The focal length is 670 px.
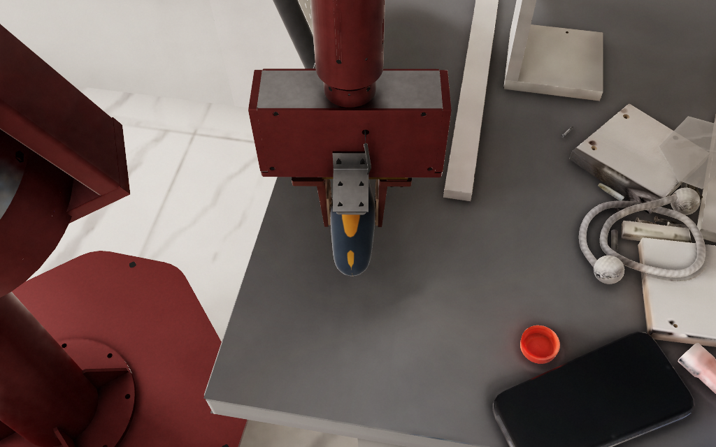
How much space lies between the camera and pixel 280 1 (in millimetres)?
989

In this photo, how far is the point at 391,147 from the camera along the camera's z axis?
1.635 feet

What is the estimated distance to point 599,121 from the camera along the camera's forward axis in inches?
30.71

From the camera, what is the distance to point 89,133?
0.832 feet

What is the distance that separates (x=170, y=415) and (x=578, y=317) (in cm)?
74.4

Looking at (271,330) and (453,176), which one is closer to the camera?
(271,330)

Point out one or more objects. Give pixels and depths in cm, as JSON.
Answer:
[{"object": "off-white c-shaped stand", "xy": [540, 63], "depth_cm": 81.6}, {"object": "black phone", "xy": [575, 406], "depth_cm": 57.8}, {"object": "pink cylinder", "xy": [701, 366], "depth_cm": 58.3}, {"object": "grey looped cord", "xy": [609, 264], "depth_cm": 63.8}, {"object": "off-white slat", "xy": [461, 156], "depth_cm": 73.6}, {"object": "orange bottle cap", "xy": [546, 341], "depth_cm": 62.1}]

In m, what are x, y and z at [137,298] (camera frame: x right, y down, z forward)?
(-0.408, 0.139, 1.246)

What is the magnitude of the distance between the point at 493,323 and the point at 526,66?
1.128 ft

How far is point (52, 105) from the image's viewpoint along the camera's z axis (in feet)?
0.775

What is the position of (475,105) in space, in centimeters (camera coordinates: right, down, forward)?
(13.5, -13.6, 77.9)

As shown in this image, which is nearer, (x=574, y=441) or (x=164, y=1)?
(x=574, y=441)

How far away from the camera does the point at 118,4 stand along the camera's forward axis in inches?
64.84

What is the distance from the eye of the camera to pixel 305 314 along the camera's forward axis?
25.37 inches

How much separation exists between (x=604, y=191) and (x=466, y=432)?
1.014ft

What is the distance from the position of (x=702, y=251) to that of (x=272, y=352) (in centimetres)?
42.3

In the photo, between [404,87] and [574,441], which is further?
[574,441]

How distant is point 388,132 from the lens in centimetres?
48.6
